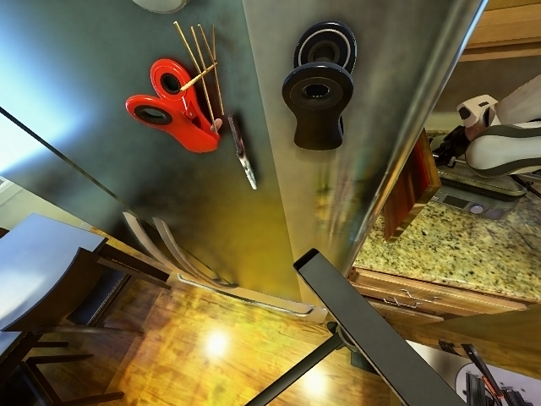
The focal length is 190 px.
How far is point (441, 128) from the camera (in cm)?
82.7
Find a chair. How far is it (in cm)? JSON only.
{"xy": [102, 277], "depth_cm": 131.4}
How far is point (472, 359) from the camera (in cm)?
49.9
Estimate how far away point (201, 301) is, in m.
1.530
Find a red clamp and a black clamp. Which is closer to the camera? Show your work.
Red clamp: pixel (180, 115), depth: about 12.5 cm
Black clamp: pixel (334, 84), depth: about 8.1 cm
Comparison: 8.1 < 12.5
Closer to the camera: black clamp
